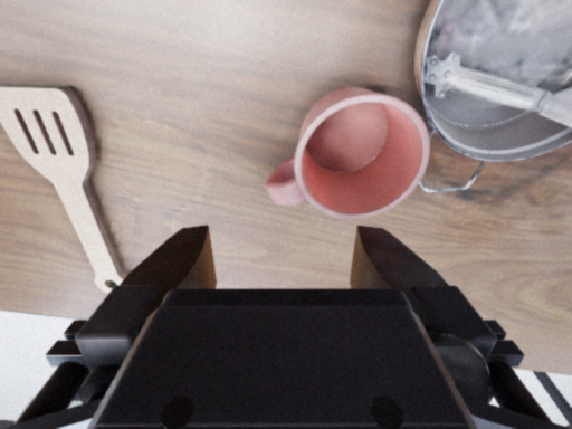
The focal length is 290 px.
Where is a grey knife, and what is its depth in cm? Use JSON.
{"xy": [447, 80], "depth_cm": 13.9}
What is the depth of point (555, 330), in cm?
27.2
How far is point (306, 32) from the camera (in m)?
0.14
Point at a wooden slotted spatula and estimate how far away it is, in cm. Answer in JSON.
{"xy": [66, 132], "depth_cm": 15.4}
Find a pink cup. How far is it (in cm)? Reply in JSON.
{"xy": [389, 154], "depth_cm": 15.8}
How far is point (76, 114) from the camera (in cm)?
14.8
